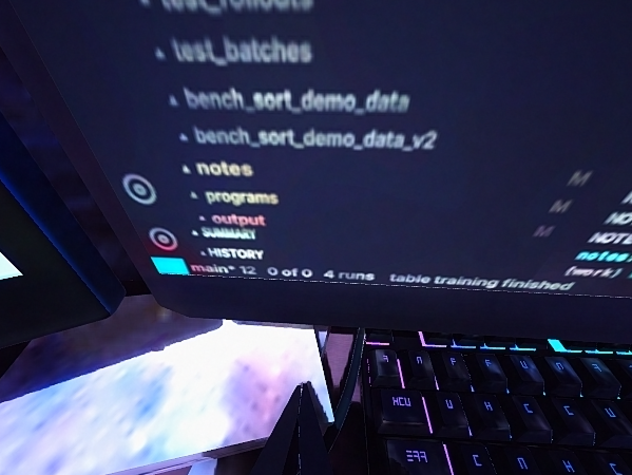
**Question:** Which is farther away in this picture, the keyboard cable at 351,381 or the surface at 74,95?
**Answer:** The keyboard cable at 351,381

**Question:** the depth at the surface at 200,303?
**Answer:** 3 inches

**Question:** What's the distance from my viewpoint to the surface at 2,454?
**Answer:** 3 inches

